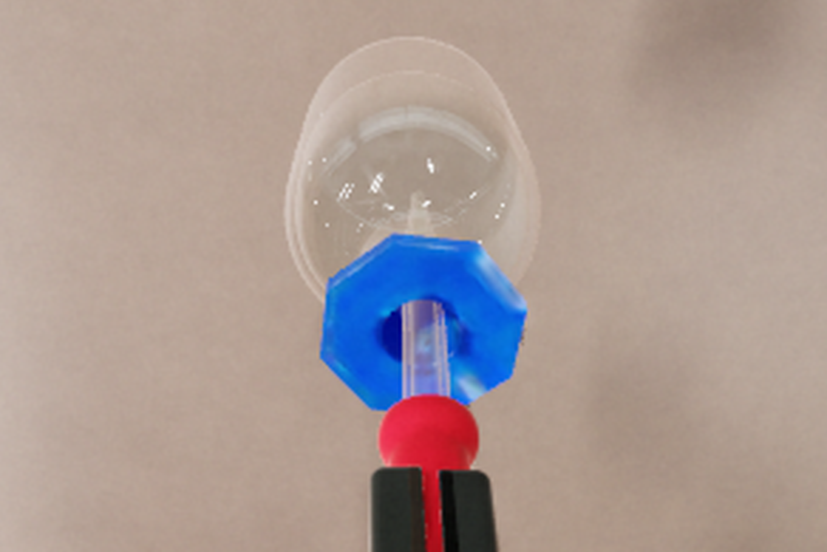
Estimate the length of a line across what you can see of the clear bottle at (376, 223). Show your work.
Physical span ≈ 5.4 cm
Edge pixels: (286, 223), (540, 223)
Span in pixels = 540 - 286 = 254 px
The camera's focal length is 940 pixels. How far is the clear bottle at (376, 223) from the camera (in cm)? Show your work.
Distance from the camera = focal length * physical span / span in pixels = 940 * 5.4 / 254 = 20.0 cm
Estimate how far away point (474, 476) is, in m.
0.127
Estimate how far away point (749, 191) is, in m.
0.265
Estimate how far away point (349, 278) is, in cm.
16.1
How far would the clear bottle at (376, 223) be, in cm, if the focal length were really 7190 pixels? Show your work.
Distance from the camera = focal length * physical span / span in pixels = 7190 * 5.4 / 254 = 152.9 cm
